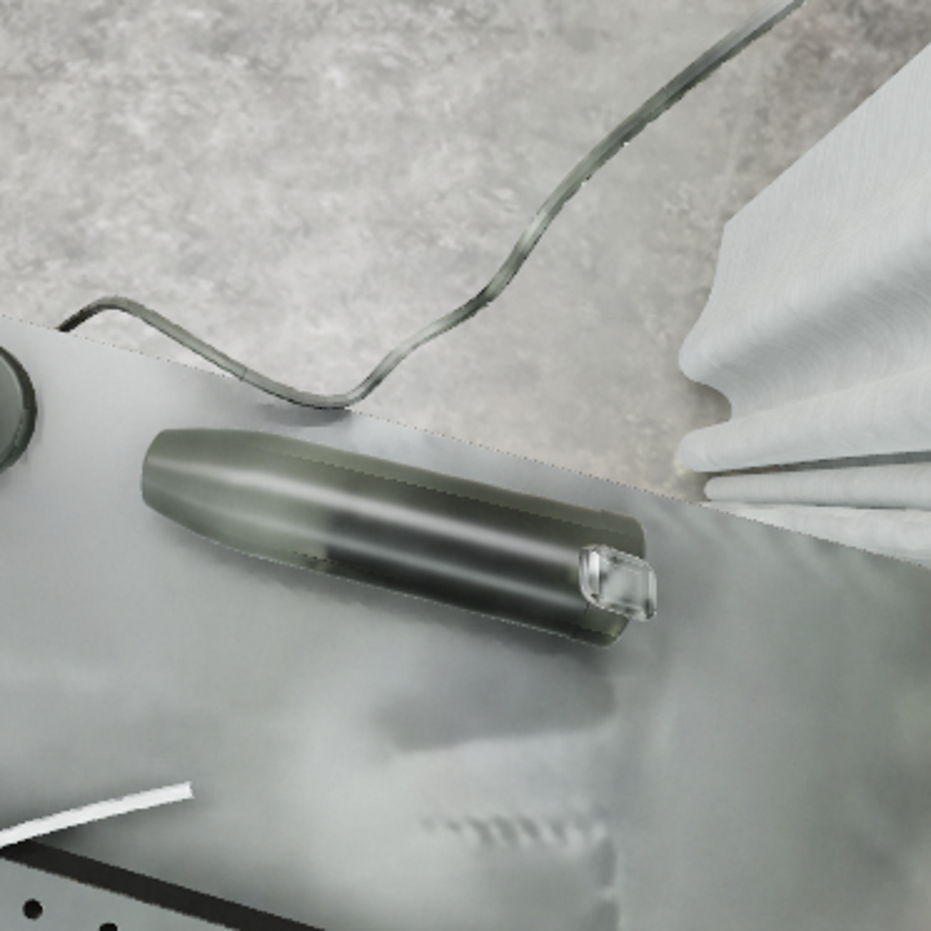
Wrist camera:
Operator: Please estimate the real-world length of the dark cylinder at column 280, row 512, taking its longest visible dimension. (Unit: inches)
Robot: 5.9 inches
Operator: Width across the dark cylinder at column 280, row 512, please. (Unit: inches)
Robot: 1.5 inches
